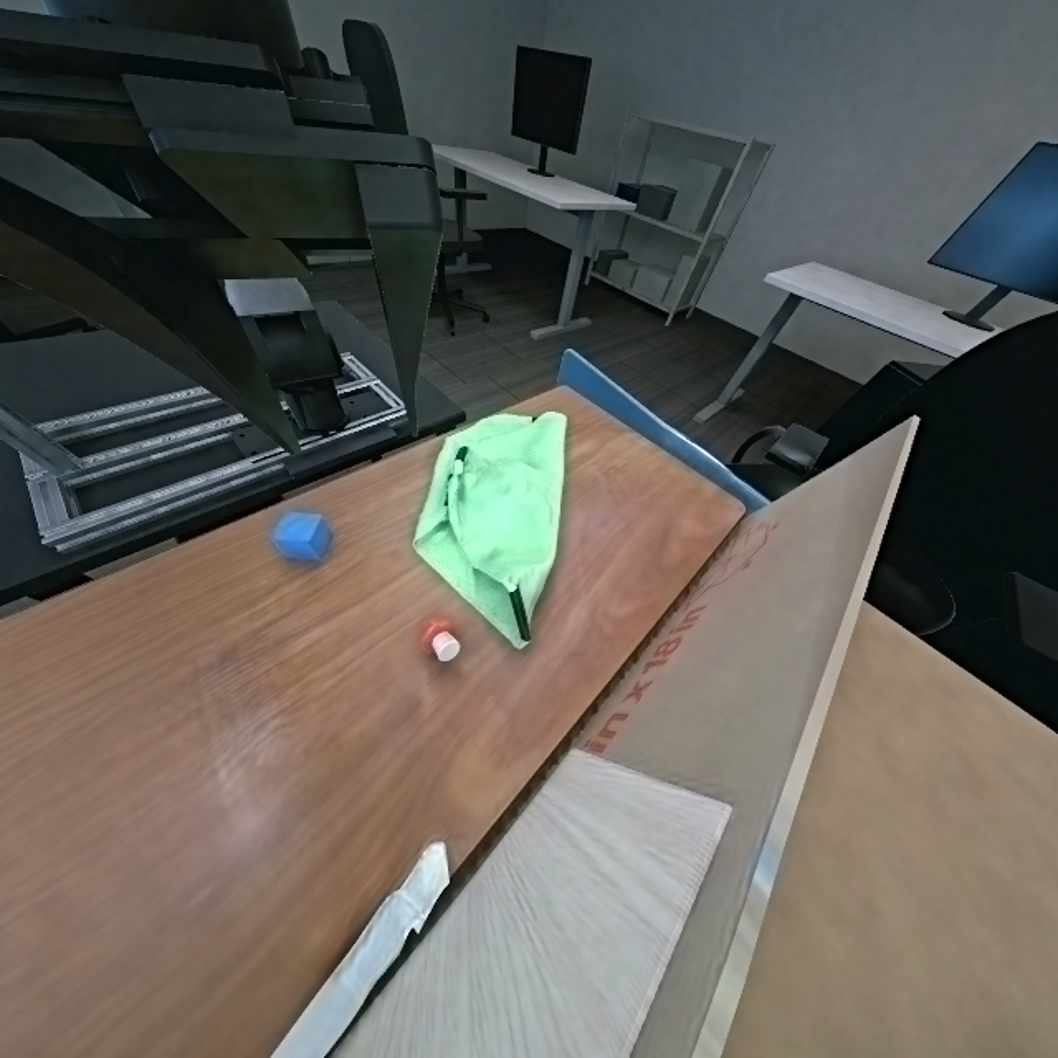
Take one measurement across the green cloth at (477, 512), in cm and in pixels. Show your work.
Actual size ≈ 14.0 cm
Opposite edges: (428, 498), (556, 536)
Size in the image = √((556 − 428)² + (536 − 498)²) = 134 px
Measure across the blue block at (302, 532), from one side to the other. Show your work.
Actual size ≈ 3.9 cm
Opposite edges: (300, 558), (304, 514)
Size in the image = √((304 − 300)² + (558 − 514)²) = 44 px
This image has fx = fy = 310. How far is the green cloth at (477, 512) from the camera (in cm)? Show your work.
Distance = focal length × actual size ÷ size in the image = 310 × 14.0 ÷ 134 = 32.4 cm
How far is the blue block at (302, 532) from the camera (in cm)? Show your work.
Distance = focal length × actual size ÷ size in the image = 310 × 3.9 ÷ 44 = 27.5 cm
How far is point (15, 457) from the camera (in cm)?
35.5
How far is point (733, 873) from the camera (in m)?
0.082
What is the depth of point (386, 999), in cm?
14.5
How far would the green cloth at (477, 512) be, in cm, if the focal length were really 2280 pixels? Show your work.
Distance = focal length × actual size ÷ size in the image = 2280 × 14.0 ÷ 134 = 238.2 cm
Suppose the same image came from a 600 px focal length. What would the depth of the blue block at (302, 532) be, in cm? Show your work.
Distance = focal length × actual size ÷ size in the image = 600 × 3.9 ÷ 44 = 53.2 cm
